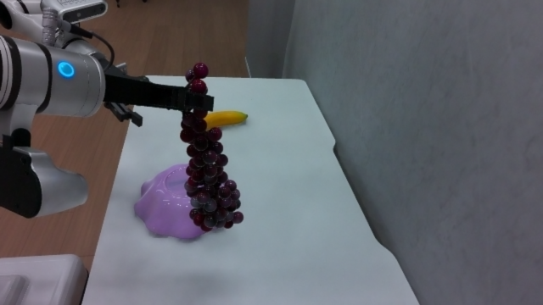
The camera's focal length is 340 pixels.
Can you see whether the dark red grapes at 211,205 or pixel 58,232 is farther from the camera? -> Pixel 58,232, by depth.
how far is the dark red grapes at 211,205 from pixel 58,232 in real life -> It comes to 139.0 cm.
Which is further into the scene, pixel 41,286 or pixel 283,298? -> Pixel 41,286 lies farther out.
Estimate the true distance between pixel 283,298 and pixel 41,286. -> I'd say 83.2 cm.
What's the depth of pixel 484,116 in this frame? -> 49.8 cm from the camera.
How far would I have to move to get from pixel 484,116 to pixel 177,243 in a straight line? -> Somewhere around 58.5 cm.
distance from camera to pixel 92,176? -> Roughly 180.7 cm from the viewpoint.
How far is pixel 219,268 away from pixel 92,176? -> That's roughly 143.8 cm.
